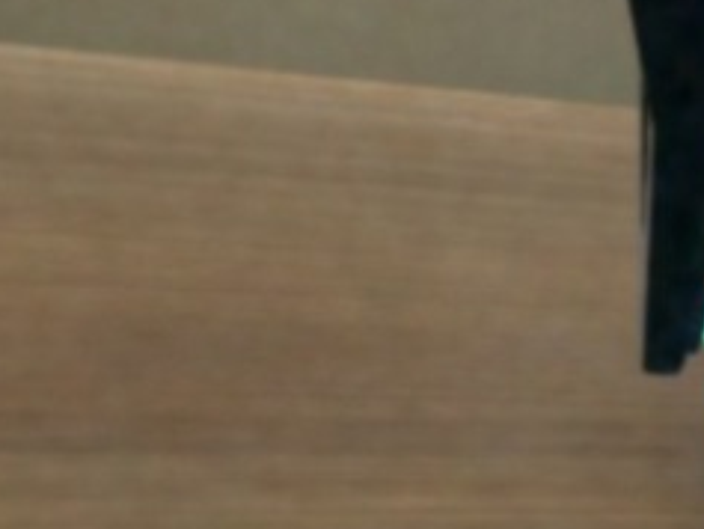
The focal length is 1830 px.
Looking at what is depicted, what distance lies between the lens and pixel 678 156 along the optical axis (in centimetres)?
20.5

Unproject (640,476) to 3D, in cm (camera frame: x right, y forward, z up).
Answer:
(4.3, 27.2, -3.2)

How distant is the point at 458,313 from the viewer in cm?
33.2

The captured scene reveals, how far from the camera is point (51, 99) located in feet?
1.427

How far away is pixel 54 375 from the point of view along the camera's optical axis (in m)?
0.283

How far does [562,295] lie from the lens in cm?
34.8

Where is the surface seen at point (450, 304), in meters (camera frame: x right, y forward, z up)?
(0.018, 0.336, -0.007)

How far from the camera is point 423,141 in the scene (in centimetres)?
44.5

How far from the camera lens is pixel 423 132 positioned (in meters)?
0.453

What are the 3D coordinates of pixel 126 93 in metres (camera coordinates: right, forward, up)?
(-0.053, 0.449, 0.040)

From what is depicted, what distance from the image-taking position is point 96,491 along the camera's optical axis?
248 millimetres

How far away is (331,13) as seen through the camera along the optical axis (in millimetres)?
497
